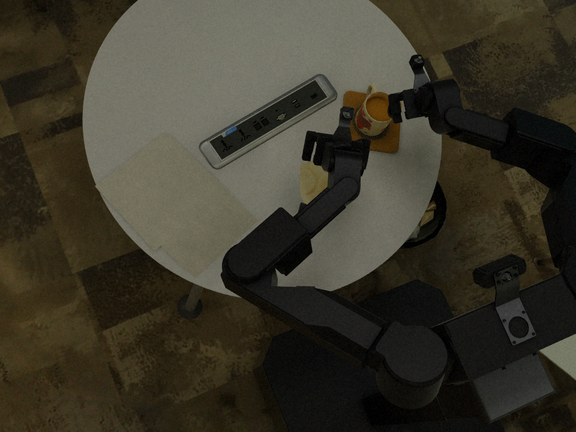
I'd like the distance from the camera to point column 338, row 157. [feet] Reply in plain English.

5.4ft from the camera.

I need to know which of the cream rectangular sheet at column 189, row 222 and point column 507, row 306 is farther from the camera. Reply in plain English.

The cream rectangular sheet at column 189, row 222 lies farther out.

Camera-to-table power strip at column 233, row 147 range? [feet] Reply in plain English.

I'd say 6.4ft.

